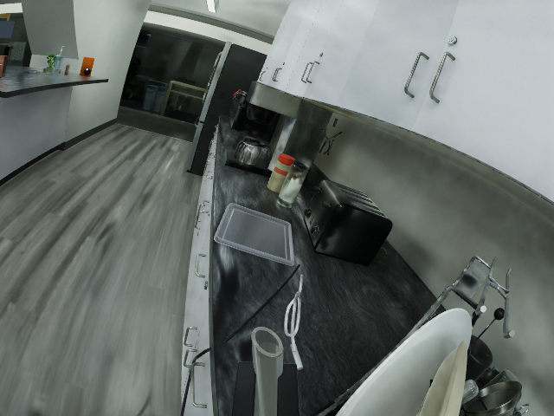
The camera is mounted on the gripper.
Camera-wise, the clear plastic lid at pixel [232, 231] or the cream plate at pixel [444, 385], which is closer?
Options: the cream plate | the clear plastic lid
the cream plate
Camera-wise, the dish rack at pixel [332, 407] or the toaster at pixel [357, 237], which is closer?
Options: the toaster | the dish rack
the dish rack
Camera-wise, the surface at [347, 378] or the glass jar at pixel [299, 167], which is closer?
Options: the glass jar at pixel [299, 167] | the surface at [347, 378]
the surface at [347, 378]
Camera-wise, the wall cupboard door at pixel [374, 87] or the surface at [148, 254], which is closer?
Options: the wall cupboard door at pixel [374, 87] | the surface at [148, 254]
the wall cupboard door at pixel [374, 87]
